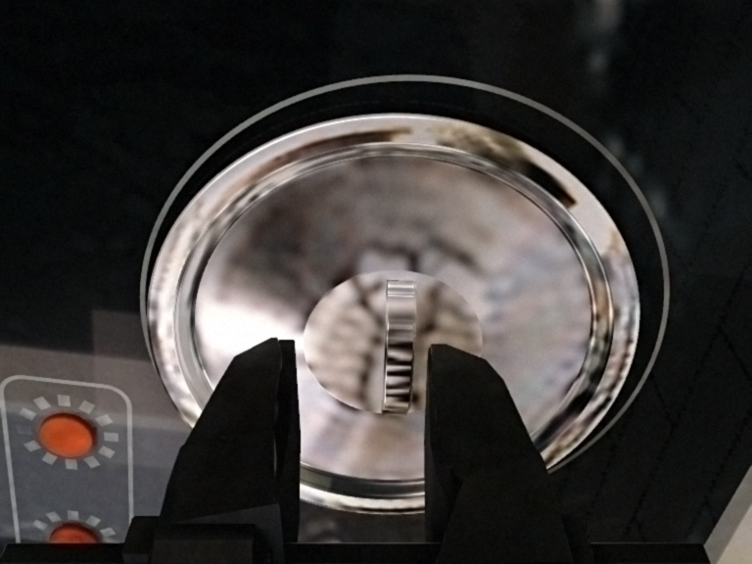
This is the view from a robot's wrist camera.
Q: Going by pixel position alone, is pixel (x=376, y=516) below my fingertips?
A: yes
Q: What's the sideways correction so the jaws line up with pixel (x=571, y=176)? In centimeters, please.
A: 3.8 right
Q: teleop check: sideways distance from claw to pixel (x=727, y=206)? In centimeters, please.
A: 6.9 right
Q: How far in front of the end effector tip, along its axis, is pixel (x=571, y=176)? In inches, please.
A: 0.7
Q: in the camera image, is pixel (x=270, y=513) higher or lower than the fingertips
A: lower
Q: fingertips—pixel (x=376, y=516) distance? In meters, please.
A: 0.062
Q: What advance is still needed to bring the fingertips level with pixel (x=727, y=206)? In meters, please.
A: 0.022
